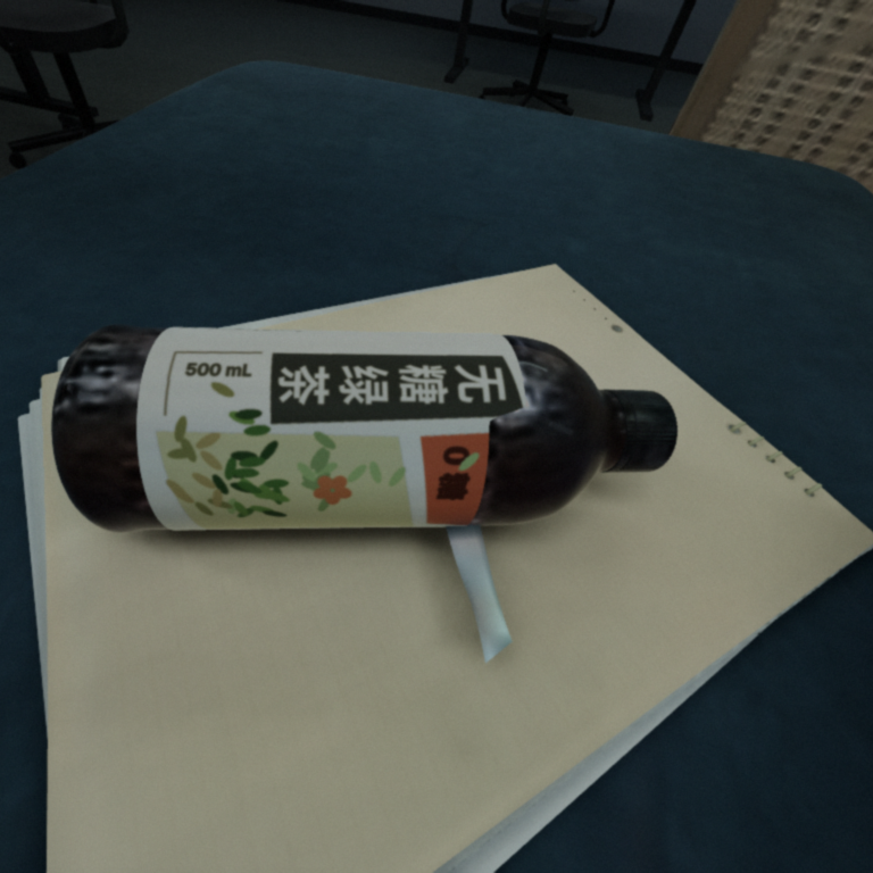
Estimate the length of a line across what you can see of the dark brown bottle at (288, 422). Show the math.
Physical span ≈ 14.1 cm
Edges: (75, 349), (552, 514)
Apparent span = √((552 - 75)² + (514 - 349)²) = 505 px
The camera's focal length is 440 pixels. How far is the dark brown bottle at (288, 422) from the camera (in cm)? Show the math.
Distance from the camera = focal length · physical span / apparent span = 440 · 14.1 / 505 = 12.3 cm
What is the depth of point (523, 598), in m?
0.15
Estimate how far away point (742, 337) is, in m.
0.27
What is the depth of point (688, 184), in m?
0.41
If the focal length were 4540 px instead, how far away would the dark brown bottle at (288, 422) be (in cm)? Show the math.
Distance from the camera = focal length · physical span / apparent span = 4540 · 14.1 / 505 = 126.8 cm
